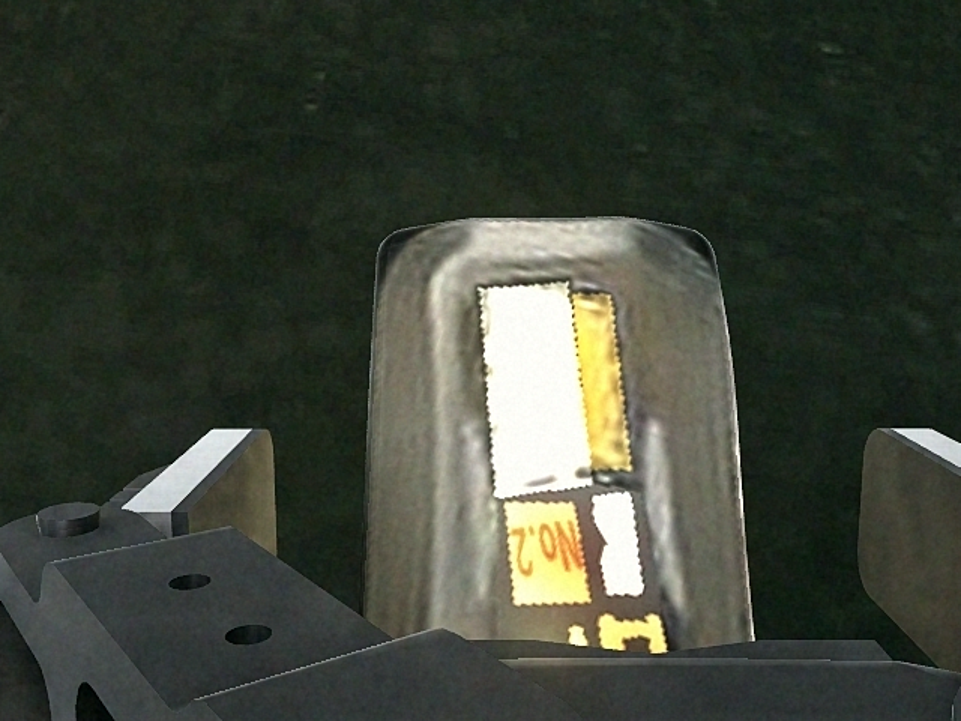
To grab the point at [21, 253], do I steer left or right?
Left, as far as I can tell.
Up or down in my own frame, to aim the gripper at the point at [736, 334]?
For pointing at the point at [736, 334], the required vertical shift in the gripper's frame is up.
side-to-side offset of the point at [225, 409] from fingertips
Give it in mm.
Roughly 53 millimeters to the left for the point at [225, 409].
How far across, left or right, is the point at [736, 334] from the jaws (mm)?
About 31 millimeters to the right, I think.
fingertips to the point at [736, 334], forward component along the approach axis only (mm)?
Roughly 37 millimeters.
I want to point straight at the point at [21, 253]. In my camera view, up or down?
I'd say up.
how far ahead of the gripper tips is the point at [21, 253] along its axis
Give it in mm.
Around 45 millimeters forward.
